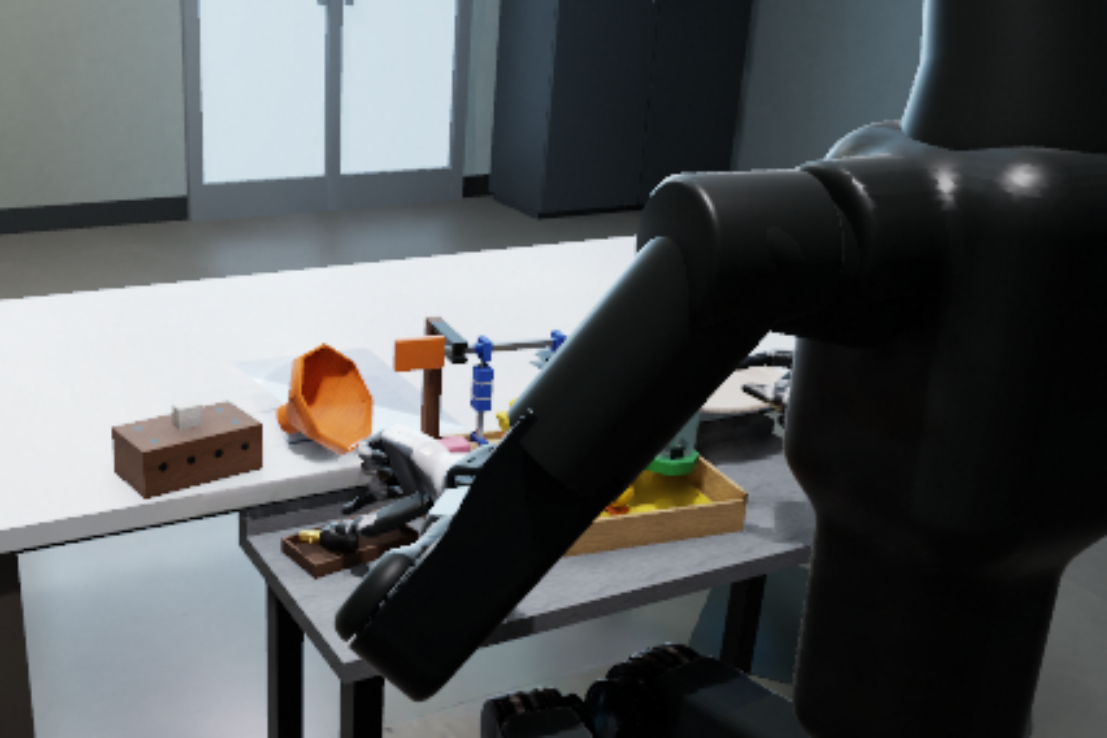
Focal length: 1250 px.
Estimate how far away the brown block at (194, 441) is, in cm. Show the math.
True span ≈ 15.1 cm
Edges: (114, 464), (261, 424)
Span in pixels = sqrt((261 - 114)^2 + (464 - 424)^2) = 152 px
Depth = focal length * true span / span in pixels = 1250 * 15.1 / 152 = 124.2 cm
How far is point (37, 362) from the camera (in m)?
1.539
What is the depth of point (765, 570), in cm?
129.1
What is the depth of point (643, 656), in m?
1.416
